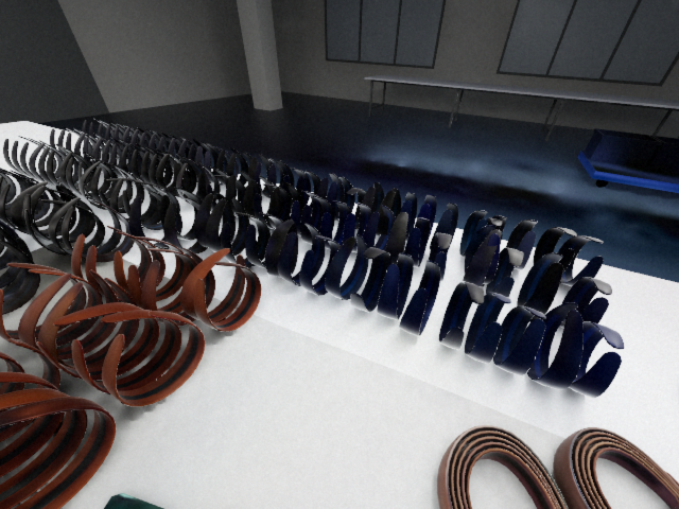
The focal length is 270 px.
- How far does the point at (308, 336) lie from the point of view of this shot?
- 52.9 cm
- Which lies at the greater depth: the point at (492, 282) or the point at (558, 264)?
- The point at (492, 282)
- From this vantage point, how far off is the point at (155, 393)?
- 43.9 cm
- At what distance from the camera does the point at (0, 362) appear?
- 50.3 cm
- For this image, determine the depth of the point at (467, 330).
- 53.3 cm
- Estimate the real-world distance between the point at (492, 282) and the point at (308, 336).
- 45.7 cm
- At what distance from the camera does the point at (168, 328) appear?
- 49.5 cm
